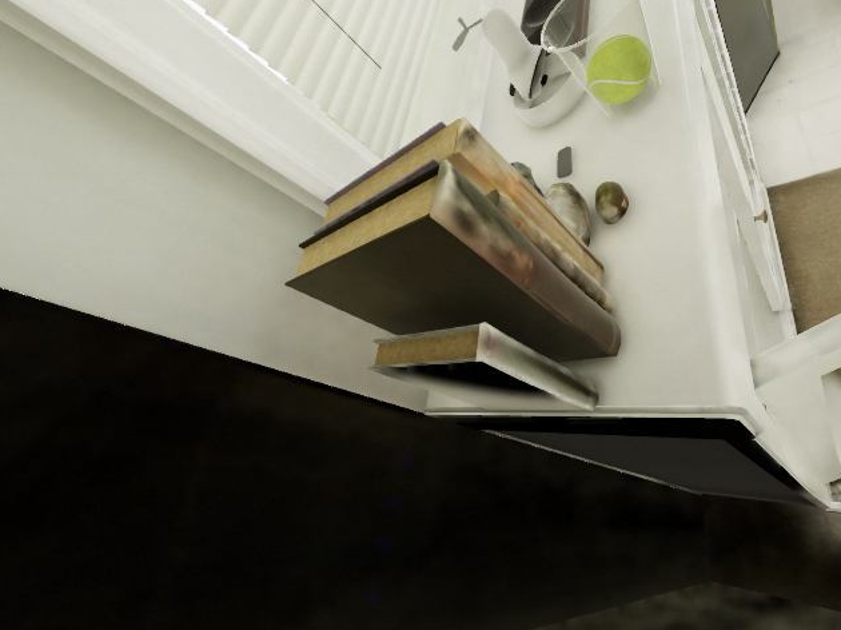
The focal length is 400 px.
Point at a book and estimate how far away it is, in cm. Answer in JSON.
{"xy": [427, 361], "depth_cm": 25.2}
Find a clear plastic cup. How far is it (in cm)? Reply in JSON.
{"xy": [602, 39], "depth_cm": 34.1}
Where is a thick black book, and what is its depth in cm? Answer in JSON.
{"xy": [475, 276], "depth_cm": 22.7}
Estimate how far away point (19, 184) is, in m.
0.23
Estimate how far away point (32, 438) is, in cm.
21.7
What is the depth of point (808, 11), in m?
1.65
